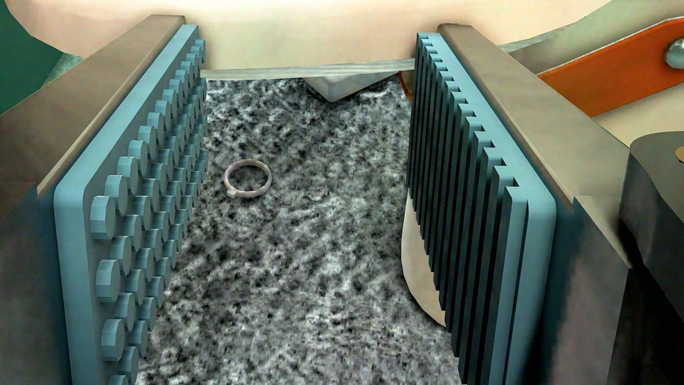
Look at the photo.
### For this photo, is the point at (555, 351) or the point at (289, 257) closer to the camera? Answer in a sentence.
In the depth comparison of the point at (555, 351) and the point at (289, 257), the closer one is the point at (555, 351).

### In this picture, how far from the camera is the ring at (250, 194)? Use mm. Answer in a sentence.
The distance between the lens and the ring at (250, 194) is 332 mm.

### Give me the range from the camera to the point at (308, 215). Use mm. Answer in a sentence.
The depth of the point at (308, 215) is 330 mm.

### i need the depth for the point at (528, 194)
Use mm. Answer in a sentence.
The distance between the lens and the point at (528, 194) is 58 mm.

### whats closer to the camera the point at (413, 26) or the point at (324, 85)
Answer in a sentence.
The nearer to the camera, of the point at (413, 26) and the point at (324, 85), is the point at (413, 26).

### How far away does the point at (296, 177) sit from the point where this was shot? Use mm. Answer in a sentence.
Looking through the camera, the point at (296, 177) is about 343 mm away.

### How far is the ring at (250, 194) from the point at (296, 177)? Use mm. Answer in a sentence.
Between the ring at (250, 194) and the point at (296, 177), the distance is 23 mm.

